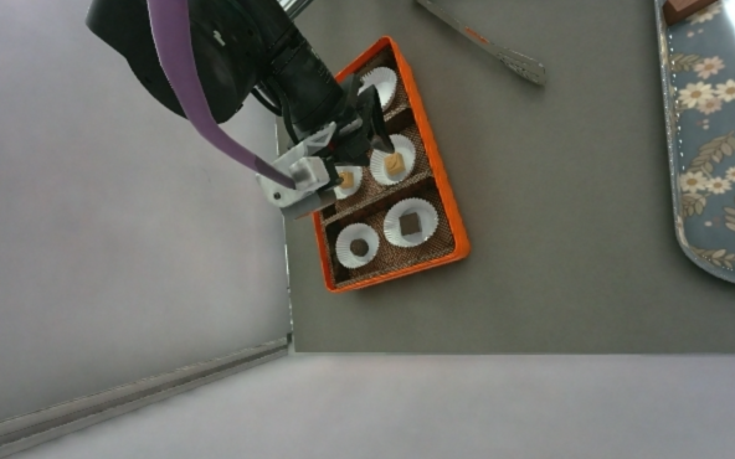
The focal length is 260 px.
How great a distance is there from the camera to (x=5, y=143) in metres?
0.320

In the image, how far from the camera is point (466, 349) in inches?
12.42

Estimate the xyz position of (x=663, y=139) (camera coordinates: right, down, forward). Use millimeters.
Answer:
(282, -85, 239)

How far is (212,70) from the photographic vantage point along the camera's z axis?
0.472 feet

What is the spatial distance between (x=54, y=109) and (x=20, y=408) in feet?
1.176

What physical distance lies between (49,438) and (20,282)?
0.169 meters

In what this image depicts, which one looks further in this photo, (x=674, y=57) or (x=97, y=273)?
(x=97, y=273)

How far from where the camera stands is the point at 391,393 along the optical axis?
244mm

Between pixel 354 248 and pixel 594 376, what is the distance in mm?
292

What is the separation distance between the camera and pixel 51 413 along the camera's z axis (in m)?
0.276

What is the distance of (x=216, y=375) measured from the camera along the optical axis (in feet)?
1.330

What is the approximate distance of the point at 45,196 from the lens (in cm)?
33.3

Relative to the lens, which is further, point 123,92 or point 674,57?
point 123,92

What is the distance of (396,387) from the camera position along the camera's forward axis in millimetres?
258

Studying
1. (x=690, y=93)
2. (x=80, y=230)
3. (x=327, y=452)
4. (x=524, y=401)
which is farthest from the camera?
(x=80, y=230)

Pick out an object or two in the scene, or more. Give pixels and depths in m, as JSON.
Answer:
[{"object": "white paper cup", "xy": [391, 227], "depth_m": 0.373}, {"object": "orange box", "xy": [466, 245], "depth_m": 0.309}, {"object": "brown rectangular chocolate", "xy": [678, 11], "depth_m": 0.229}]

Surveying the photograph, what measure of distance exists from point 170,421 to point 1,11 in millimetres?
540

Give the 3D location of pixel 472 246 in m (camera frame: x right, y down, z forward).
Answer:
(0.135, 0.022, 0.325)
